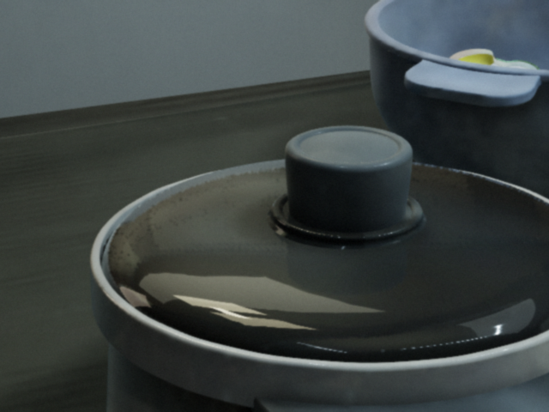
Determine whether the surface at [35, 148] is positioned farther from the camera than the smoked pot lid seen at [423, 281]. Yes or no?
yes
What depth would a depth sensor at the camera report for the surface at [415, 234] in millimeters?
337mm
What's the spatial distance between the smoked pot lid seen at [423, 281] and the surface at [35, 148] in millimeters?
285mm
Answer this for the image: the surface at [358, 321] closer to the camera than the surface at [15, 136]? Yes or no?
yes
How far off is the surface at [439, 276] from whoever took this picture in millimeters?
318mm
